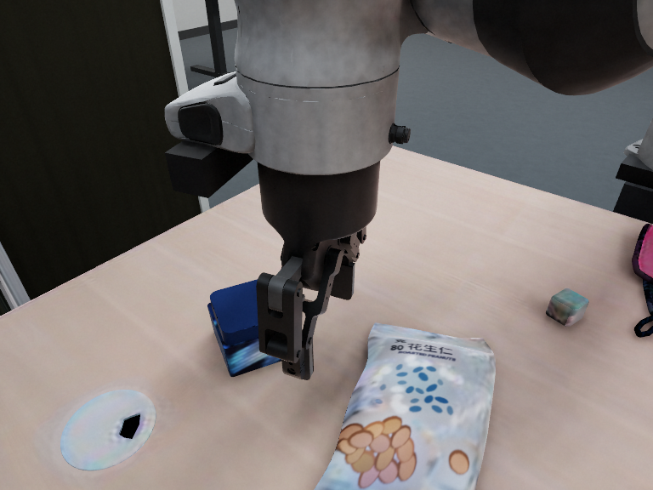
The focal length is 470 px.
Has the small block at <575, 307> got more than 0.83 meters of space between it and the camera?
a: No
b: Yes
a
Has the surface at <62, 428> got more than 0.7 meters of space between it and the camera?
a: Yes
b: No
b
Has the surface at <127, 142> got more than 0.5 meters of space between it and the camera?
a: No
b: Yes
b
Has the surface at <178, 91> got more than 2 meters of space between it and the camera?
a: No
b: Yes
a
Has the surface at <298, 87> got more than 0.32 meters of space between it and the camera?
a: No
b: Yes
a
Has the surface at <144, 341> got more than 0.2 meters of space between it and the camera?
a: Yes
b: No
a
